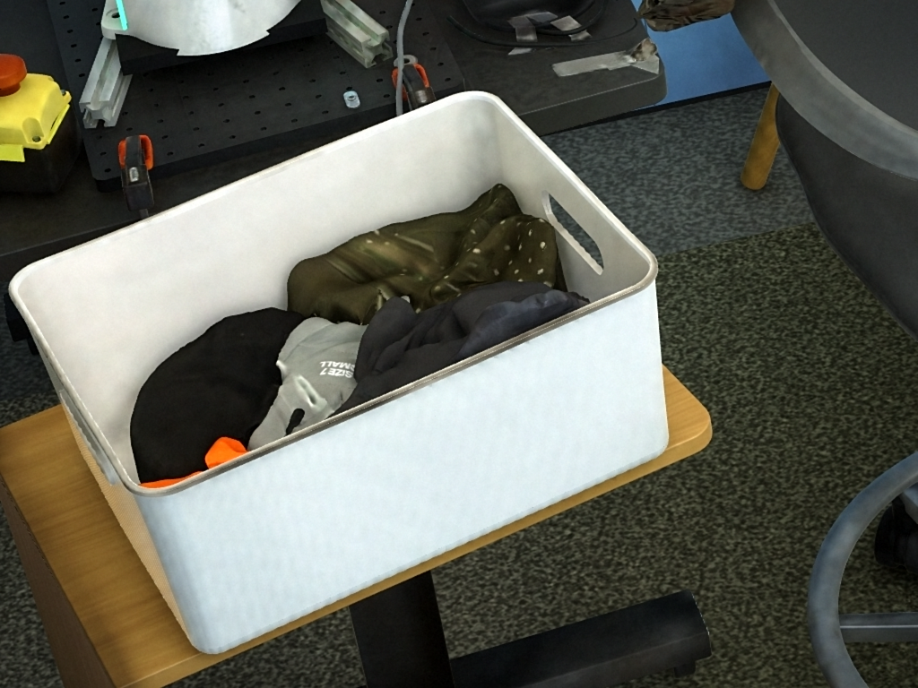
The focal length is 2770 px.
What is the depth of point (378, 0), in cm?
232.9
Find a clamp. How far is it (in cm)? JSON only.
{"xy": [138, 198], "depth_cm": 211.4}
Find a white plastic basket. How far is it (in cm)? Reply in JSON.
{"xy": [99, 332], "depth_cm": 201.2}
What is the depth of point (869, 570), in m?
2.805
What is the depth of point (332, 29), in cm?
229.5
